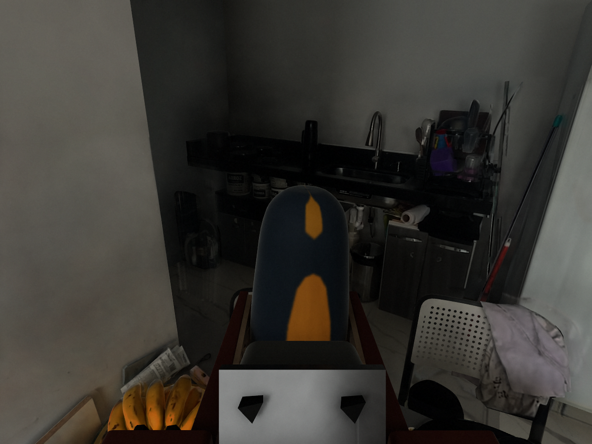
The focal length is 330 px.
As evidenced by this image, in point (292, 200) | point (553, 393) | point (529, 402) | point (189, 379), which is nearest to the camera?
point (292, 200)

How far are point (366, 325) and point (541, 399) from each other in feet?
4.26

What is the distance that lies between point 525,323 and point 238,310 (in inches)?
47.31

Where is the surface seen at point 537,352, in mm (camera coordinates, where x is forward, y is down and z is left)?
(1015, 399, -736)

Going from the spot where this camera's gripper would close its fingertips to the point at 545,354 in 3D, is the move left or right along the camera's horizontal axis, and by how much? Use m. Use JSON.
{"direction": "right", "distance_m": 0.748}

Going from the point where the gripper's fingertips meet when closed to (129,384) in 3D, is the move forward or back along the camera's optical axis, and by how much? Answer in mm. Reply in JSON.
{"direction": "forward", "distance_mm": 643}

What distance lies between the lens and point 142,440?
7.9 centimetres

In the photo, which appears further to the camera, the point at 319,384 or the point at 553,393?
the point at 553,393

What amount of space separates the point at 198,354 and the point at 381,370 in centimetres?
103.5

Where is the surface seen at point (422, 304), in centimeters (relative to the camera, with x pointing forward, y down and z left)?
(119.2, 29.6, -45.6)

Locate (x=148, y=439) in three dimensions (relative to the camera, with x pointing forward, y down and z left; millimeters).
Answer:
(79, 52, 35)

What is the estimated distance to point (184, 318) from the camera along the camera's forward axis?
1.13 m

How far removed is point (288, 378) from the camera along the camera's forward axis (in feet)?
0.18

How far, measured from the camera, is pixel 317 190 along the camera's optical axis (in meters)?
0.11

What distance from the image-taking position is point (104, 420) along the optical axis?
77.9 cm

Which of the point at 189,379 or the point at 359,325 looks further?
the point at 189,379

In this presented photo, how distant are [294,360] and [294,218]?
5.0cm

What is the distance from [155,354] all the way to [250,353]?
934 mm

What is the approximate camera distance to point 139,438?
79 mm

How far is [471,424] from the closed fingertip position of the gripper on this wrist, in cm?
81.0

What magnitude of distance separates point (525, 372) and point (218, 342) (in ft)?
3.15

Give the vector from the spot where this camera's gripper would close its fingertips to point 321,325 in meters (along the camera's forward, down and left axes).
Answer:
(-0.037, -0.006, -0.007)

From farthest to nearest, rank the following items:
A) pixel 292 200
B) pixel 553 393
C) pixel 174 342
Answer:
pixel 553 393 → pixel 174 342 → pixel 292 200

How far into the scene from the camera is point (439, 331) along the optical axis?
118.8 cm

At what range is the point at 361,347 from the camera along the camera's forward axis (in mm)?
116

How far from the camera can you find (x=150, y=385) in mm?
740

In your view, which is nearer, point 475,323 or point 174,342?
point 174,342
